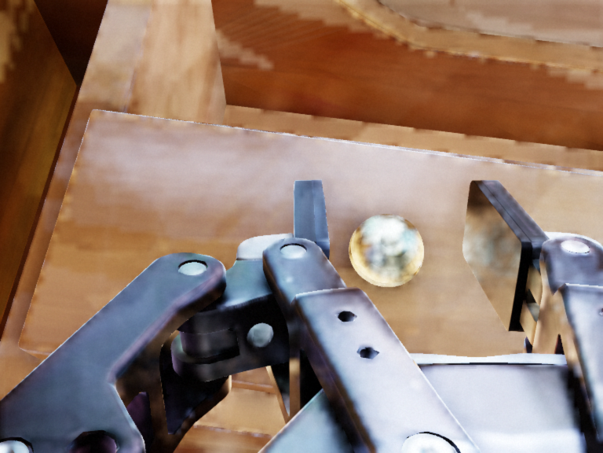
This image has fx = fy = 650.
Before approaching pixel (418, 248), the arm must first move 9 millimetres to the right and 14 millimetres down.
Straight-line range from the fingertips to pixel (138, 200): 83 millimetres.
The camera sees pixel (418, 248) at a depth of 182 millimetres.
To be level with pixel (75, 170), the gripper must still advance 44 millimetres.
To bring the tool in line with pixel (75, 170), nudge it left.
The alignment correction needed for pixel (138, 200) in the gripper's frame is 74 millimetres to the left and 11 millimetres down.
